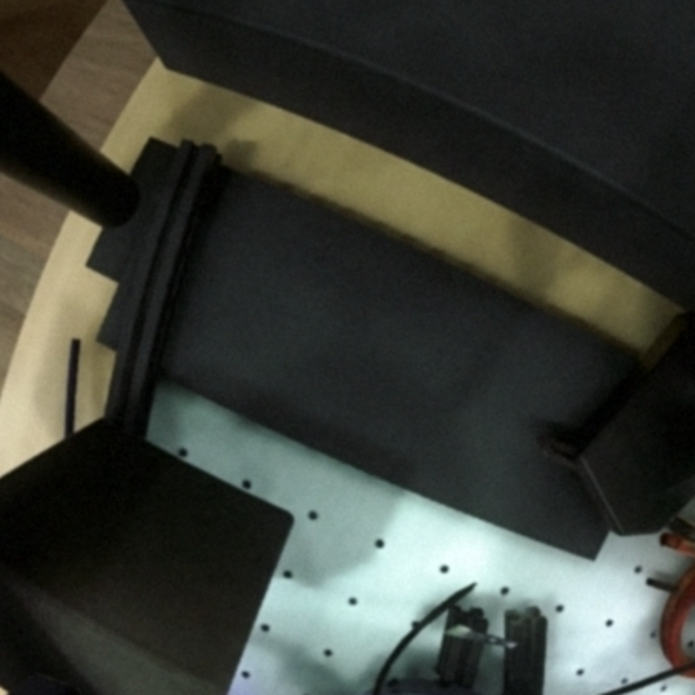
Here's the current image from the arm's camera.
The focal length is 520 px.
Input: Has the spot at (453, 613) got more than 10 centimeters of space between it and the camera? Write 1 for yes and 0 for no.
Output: 1
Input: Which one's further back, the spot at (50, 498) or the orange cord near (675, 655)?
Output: The orange cord near (675, 655)
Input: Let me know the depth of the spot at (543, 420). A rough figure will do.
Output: Approx. 26 centimeters
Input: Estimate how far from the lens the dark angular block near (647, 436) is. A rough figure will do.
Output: Approx. 24 centimeters
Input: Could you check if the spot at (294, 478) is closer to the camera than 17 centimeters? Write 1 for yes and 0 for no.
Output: 0
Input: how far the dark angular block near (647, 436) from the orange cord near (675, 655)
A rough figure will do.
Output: Approx. 16 centimeters
